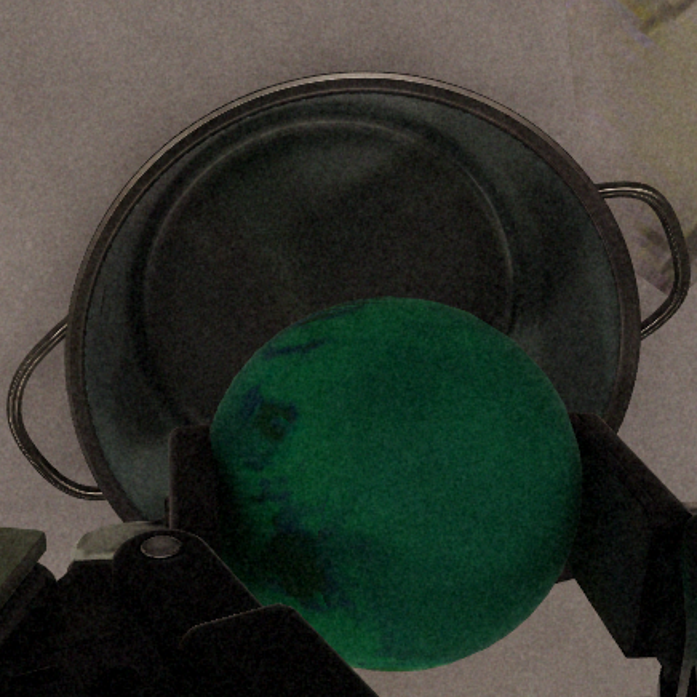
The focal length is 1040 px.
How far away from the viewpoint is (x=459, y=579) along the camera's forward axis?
0.453 ft

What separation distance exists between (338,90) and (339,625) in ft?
0.358

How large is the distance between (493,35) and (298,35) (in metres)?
0.047

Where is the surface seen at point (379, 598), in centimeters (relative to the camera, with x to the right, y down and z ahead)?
(0.4, 3.4, 13.8)

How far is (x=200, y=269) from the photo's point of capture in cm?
26.7

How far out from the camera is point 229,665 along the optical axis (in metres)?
0.091

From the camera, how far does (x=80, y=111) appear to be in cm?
25.2

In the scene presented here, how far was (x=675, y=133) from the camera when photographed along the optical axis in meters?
0.275

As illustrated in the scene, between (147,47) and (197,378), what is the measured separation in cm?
8.4

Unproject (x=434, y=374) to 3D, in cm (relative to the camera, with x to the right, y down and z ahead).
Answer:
(1.1, 0.4, 14.2)

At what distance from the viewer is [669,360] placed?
0.295 m

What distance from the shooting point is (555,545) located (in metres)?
0.147

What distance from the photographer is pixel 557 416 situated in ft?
0.495

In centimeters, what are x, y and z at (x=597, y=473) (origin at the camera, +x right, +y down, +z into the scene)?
(3.5, 1.8, 15.3)

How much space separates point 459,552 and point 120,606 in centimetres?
4.6

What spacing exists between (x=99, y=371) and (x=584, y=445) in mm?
116

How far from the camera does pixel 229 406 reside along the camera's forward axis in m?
0.153
